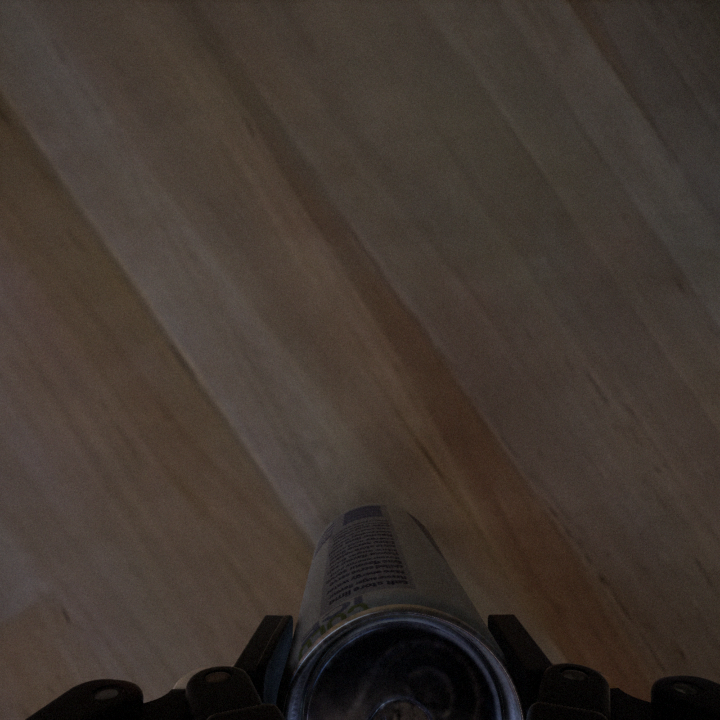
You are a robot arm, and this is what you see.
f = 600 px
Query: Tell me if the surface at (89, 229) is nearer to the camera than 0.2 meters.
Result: no
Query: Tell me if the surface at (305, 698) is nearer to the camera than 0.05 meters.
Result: no
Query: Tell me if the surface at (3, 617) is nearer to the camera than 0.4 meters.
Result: yes
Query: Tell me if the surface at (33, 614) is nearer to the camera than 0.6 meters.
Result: yes
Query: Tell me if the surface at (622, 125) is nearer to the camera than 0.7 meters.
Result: yes
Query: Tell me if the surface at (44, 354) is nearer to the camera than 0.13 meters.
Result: no
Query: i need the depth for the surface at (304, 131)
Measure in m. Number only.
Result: 0.295
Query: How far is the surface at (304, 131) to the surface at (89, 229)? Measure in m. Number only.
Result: 0.111
